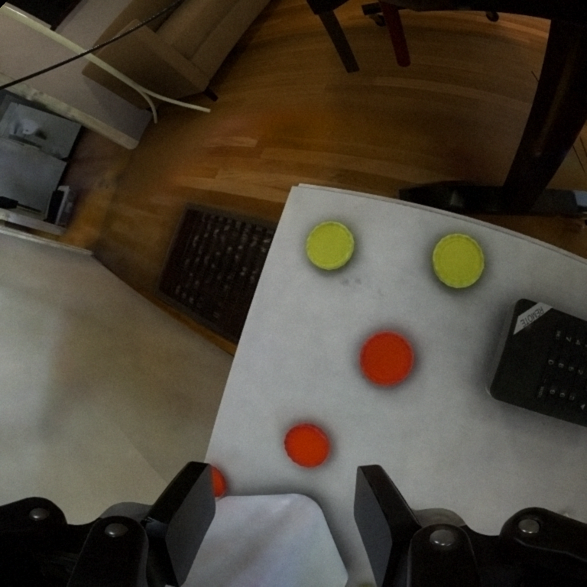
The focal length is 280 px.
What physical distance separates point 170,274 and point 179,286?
0.088 meters

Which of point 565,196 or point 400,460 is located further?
point 565,196

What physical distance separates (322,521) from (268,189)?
1.022m

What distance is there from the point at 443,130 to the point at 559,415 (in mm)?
950

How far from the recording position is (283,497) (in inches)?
6.38

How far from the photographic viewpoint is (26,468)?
0.181 meters

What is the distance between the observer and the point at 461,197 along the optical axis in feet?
1.940

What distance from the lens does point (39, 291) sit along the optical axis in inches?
26.33

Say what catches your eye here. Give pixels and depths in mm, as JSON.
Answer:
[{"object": "yellow token", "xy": [466, 264], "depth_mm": 143}, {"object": "red token", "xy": [308, 449], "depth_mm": 171}]

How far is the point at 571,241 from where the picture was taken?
1.715 feet

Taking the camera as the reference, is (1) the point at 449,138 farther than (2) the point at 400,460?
Yes

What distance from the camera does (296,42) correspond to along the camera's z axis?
109.0 centimetres

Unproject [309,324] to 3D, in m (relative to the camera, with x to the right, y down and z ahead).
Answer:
(0.011, 0.021, 0.188)

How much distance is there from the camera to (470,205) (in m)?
0.579

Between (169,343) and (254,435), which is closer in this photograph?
(254,435)

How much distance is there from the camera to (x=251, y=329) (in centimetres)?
20.8

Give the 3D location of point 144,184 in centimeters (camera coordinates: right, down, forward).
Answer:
(-89.6, -65.3, 144.4)

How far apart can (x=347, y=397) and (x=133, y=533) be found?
15.3 cm
